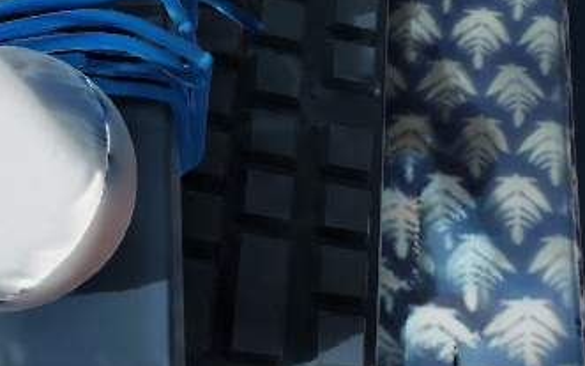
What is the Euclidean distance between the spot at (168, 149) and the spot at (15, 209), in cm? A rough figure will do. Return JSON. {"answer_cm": 7}
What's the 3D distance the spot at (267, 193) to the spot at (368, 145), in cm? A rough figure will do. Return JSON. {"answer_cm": 4}
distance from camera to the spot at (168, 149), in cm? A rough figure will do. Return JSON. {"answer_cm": 22}
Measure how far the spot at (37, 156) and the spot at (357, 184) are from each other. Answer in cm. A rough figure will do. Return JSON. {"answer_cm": 16}
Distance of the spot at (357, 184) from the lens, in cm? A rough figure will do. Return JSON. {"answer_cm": 31}
